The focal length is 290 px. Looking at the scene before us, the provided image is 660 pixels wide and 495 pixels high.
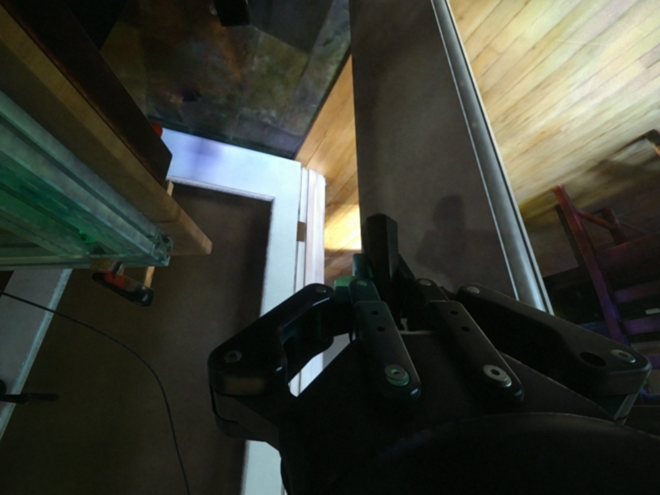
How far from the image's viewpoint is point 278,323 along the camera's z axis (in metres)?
0.097

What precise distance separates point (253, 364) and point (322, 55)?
1.024 meters

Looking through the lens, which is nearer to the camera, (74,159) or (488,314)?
(488,314)

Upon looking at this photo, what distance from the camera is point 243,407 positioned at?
79mm

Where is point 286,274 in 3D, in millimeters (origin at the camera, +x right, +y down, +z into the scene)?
(-153, 93, 1010)

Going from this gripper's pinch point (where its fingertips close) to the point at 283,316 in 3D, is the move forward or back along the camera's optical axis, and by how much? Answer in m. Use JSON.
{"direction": "back", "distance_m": 0.071}

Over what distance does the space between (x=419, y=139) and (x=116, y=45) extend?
3.554ft

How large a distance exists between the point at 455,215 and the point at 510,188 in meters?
0.037

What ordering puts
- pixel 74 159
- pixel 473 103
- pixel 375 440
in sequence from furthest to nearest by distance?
pixel 74 159
pixel 473 103
pixel 375 440

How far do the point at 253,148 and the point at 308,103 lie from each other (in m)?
0.331

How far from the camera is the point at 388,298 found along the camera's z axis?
0.140m

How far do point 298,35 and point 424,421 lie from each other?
102.2 cm

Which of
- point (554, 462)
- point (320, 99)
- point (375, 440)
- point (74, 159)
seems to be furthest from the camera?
point (320, 99)

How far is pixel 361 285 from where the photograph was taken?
0.412ft

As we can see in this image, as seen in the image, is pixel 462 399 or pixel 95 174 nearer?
pixel 462 399

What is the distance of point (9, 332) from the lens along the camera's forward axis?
69.9 centimetres

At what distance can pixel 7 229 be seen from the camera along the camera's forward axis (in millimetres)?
291

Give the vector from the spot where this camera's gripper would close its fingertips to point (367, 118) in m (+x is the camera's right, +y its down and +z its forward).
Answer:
(0.012, -0.146, 0.125)

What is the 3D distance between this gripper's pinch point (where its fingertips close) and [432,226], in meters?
0.060

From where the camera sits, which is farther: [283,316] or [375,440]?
[283,316]

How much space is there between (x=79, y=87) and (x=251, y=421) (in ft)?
0.908

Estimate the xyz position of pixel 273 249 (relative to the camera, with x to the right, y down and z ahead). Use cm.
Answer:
(-20.3, 0.8, 103.1)

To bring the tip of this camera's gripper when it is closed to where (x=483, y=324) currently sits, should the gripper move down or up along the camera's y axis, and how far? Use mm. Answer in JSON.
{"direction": "down", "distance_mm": 22}

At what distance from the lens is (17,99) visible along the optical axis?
8.05 inches

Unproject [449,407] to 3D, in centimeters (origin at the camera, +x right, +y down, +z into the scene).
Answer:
(2.9, 3.9, 7.0)

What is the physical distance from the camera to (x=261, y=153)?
119.0 cm

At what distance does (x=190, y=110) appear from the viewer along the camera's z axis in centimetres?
106.6
